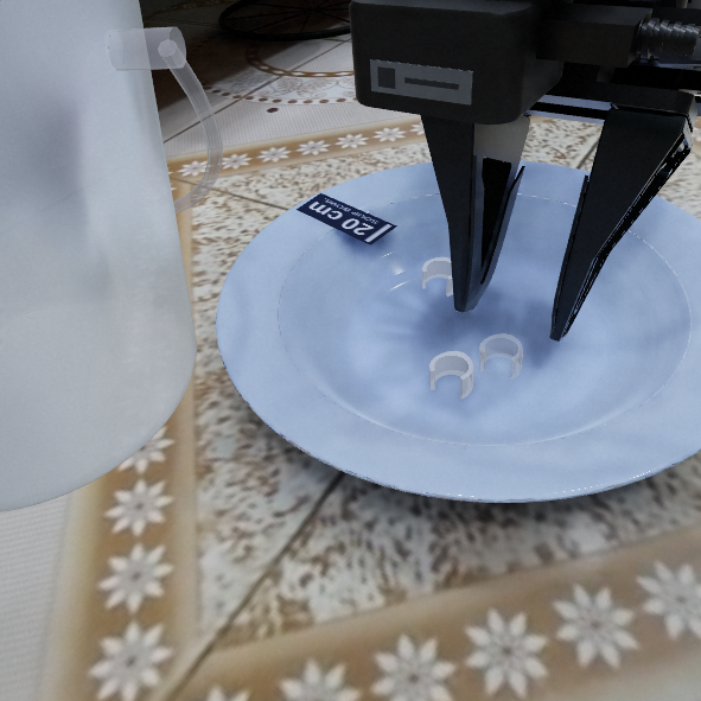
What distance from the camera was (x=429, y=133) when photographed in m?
0.205

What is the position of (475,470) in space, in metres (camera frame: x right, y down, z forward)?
(0.035, 0.034, 0.180)

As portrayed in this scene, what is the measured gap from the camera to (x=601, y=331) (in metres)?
0.255

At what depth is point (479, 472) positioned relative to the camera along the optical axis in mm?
179

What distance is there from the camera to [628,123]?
173 mm

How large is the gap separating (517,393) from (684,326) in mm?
63

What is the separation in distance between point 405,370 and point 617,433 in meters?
0.090

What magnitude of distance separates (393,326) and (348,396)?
0.176 feet

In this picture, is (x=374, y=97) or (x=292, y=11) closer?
(x=374, y=97)

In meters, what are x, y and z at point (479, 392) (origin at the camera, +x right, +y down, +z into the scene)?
(0.049, 0.016, 0.242)

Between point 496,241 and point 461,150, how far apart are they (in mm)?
48

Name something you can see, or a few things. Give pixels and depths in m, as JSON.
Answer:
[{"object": "small white plastic clip", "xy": [443, 364], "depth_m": 0.245}]

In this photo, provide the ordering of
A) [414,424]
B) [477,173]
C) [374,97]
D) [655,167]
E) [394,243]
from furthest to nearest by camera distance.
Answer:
[394,243], [414,424], [477,173], [655,167], [374,97]

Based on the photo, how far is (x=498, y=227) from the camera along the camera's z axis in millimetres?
240

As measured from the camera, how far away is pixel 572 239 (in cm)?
19.8

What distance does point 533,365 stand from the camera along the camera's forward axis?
0.249 meters

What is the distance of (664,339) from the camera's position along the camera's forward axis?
0.747 ft

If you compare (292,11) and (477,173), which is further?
(292,11)
